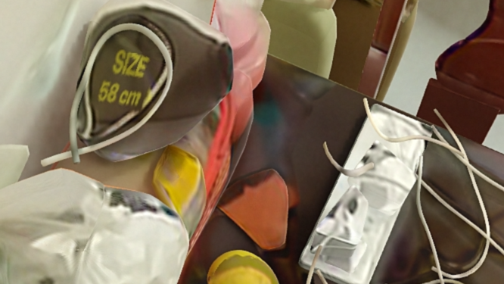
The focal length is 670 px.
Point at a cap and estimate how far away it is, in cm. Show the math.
Pixel: (136, 102)
Endpoints: (124, 159), (177, 6)
Size in pixels = √((177 − 124)² + (159 − 6)²) = 162 px
Actual size ≈ 16.6 cm
Distance = focal length × actual size / size in pixels = 670 × 16.6 / 162 = 68.7 cm
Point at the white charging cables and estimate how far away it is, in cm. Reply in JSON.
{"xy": [459, 156], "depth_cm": 81.5}
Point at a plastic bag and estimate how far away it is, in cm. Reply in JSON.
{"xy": [66, 236], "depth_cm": 55.0}
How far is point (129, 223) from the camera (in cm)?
57.4
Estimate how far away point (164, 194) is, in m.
0.67
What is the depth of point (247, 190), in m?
0.78
